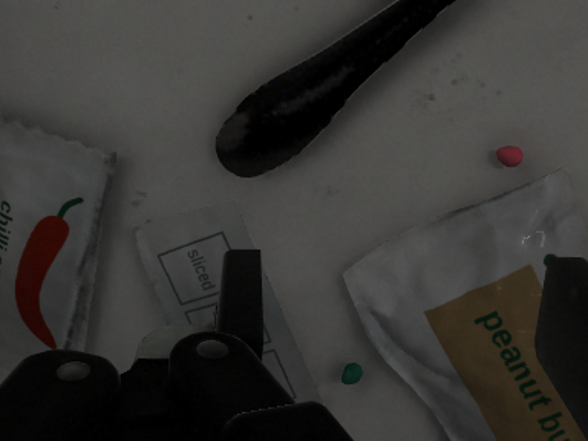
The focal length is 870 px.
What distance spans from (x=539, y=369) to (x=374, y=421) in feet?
0.183

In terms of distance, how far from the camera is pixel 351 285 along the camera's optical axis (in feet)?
0.834

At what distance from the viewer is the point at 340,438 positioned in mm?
96

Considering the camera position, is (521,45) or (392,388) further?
(392,388)

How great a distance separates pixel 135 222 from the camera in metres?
0.267

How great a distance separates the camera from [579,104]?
228 mm

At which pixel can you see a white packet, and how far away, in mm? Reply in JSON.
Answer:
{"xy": [45, 219], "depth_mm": 265}

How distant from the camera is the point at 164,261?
0.266 meters

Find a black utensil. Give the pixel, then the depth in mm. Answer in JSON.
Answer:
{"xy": [297, 117], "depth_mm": 239}

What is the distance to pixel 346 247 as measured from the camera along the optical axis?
0.834 ft

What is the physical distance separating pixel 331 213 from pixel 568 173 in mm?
65

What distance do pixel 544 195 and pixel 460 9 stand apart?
5.4cm

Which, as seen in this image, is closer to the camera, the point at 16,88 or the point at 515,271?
the point at 515,271

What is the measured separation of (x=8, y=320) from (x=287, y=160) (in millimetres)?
109

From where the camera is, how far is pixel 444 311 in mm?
244

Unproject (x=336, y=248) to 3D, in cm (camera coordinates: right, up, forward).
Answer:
(1.2, -0.8, 25.5)

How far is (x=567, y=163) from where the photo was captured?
23.3 centimetres

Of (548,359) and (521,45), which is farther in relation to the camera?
(521,45)

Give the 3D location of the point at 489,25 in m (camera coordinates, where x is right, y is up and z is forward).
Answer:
(0.050, 0.050, 0.226)
